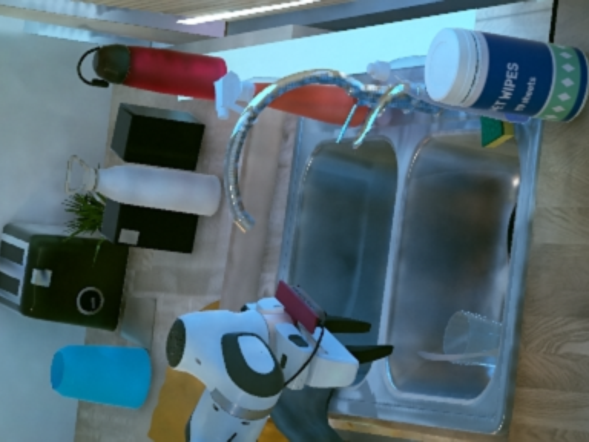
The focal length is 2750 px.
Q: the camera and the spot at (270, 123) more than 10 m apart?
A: No.
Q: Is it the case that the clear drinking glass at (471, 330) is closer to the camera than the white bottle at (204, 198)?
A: Yes.
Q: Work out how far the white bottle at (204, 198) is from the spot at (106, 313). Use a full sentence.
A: Measured in 3D, the distance from the white bottle at (204, 198) to the spot at (106, 313) is 0.49 m.
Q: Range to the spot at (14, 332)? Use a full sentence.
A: The estimated depth of the spot at (14, 332) from the camera is 5.40 m.
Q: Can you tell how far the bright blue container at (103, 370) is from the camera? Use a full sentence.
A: From where the picture was taken, the bright blue container at (103, 370) is about 5.07 m away.
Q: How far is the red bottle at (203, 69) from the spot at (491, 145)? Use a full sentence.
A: The real-world distance between the red bottle at (203, 69) and the spot at (491, 145) is approximately 1.08 m.
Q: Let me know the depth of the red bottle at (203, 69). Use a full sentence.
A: The red bottle at (203, 69) appears at a camera distance of 4.91 m.
